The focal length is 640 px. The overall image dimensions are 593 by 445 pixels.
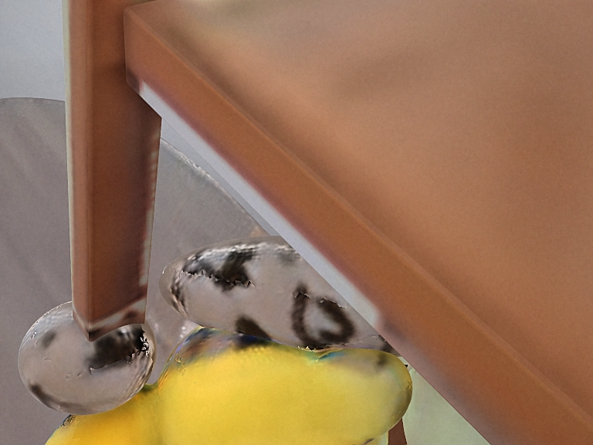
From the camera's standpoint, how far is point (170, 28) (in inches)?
6.99

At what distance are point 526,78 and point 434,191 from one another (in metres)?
0.066

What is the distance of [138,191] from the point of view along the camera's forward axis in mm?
235

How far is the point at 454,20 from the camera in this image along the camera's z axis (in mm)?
206

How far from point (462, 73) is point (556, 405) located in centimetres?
10.4

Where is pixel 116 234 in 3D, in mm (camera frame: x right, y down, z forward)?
(-68, 5, 241)

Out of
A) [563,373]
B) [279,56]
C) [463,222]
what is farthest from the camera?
[279,56]

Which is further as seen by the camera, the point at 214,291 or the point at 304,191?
the point at 214,291

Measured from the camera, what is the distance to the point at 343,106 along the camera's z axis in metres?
0.163

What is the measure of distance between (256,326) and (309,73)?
161 millimetres

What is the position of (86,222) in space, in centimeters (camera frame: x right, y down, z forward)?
(-7.6, 0.0, 23.0)

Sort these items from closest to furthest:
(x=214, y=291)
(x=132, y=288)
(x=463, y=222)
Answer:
1. (x=463, y=222)
2. (x=132, y=288)
3. (x=214, y=291)

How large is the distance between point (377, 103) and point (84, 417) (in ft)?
0.752

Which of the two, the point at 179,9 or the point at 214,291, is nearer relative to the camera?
the point at 179,9

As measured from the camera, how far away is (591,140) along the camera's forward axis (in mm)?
169

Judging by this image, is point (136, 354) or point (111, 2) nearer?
point (111, 2)

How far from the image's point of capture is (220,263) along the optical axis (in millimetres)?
313

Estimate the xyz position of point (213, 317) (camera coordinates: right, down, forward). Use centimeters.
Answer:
(-4.1, 4.6, 31.4)

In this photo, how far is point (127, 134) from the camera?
0.213 m

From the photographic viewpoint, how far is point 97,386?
0.276 m

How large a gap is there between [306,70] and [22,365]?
0.198m

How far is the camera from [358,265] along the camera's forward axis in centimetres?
14.2

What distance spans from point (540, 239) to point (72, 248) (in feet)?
0.589
